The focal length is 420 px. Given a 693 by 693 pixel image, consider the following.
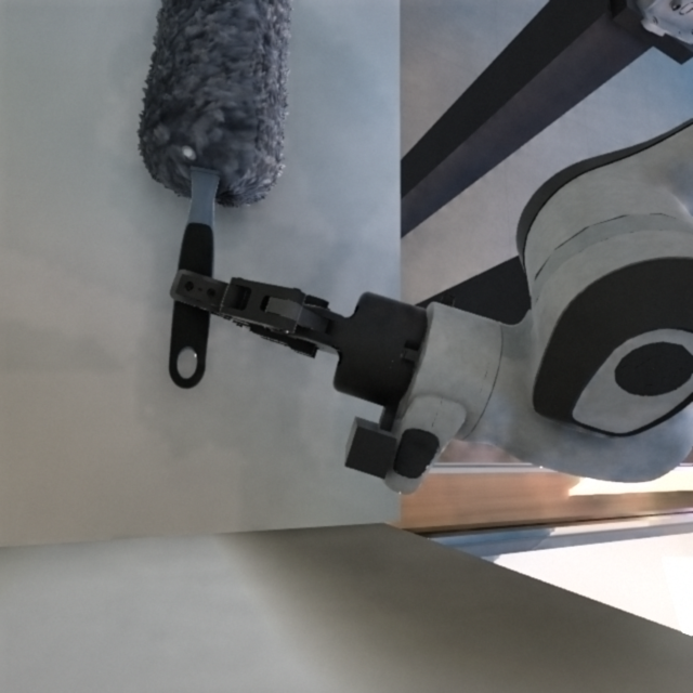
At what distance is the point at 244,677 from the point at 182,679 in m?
0.020

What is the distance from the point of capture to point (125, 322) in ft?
1.141

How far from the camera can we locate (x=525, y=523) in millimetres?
1028

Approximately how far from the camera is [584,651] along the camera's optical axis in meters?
0.163

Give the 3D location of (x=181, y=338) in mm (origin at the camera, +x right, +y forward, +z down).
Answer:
(-115, 295, -6)

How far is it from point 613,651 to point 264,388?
0.971 ft

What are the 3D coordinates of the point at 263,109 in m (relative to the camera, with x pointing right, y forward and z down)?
(-0.065, 0.332, -0.185)

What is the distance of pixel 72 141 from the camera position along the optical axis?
35.6 cm

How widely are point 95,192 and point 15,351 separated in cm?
14.4

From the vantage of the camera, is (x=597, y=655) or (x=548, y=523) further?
(x=548, y=523)

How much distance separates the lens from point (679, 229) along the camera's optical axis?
0.683 feet

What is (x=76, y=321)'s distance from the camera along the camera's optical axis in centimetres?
33.3

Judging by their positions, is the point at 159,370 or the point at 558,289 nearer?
the point at 558,289

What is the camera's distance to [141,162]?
0.377m

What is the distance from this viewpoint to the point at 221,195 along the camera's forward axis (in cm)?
34.2

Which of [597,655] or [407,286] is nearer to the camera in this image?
[597,655]

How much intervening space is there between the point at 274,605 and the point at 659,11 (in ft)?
3.441
